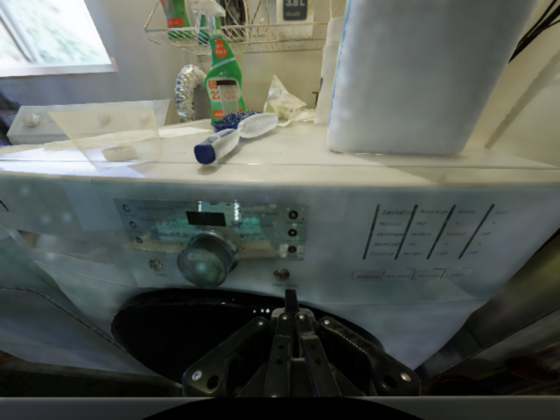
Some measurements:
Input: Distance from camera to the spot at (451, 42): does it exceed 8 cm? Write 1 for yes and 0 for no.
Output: 1
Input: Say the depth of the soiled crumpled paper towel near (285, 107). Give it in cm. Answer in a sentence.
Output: In this image, the depth of the soiled crumpled paper towel near (285, 107) is roughly 53.0 cm.
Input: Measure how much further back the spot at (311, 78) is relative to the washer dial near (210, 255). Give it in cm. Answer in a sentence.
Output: From the camera, the spot at (311, 78) is more distant than the washer dial near (210, 255) by 71.5 cm.
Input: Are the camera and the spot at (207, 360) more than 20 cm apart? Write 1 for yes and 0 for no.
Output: 0
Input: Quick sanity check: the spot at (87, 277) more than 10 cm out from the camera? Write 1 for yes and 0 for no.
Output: 1
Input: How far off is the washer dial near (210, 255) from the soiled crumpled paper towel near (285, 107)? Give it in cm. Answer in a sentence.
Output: The segment joining the soiled crumpled paper towel near (285, 107) and the washer dial near (210, 255) has a length of 53.9 cm.
